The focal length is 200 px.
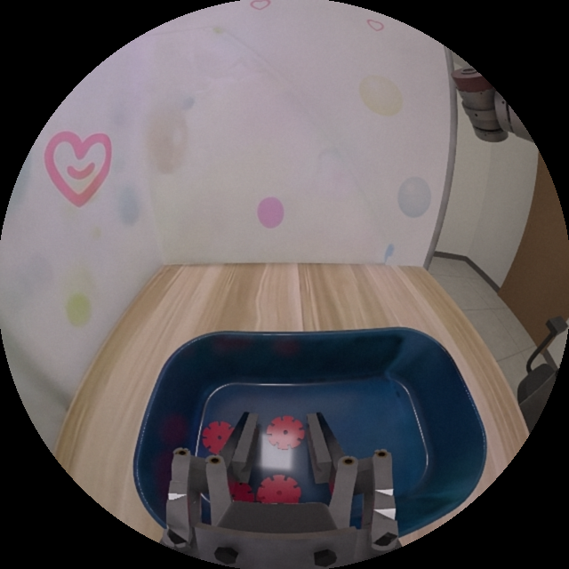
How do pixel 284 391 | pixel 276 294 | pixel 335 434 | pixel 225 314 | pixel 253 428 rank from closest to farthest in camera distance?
pixel 253 428, pixel 335 434, pixel 284 391, pixel 225 314, pixel 276 294

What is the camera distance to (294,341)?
0.157 meters

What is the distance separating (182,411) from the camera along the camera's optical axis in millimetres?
127

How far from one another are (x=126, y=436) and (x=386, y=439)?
252mm

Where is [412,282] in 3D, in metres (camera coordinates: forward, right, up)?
(0.334, 0.253, 0.004)

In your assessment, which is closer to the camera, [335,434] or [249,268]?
[335,434]

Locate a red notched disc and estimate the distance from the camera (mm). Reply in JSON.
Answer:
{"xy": [293, 436], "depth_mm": 134}

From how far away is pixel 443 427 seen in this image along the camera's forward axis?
0.329 feet

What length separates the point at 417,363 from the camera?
154mm

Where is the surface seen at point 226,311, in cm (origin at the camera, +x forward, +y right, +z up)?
(27.3, -8.3, -3.9)

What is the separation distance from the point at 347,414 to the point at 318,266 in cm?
27.6

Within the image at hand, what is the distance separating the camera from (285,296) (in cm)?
30.2

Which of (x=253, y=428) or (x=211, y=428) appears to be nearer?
(x=253, y=428)

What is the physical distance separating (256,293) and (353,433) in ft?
0.769

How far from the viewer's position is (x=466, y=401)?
0.289 feet

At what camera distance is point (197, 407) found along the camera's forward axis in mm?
149

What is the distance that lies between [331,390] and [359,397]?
3.0cm

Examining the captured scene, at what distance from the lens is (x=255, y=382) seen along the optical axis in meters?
0.180
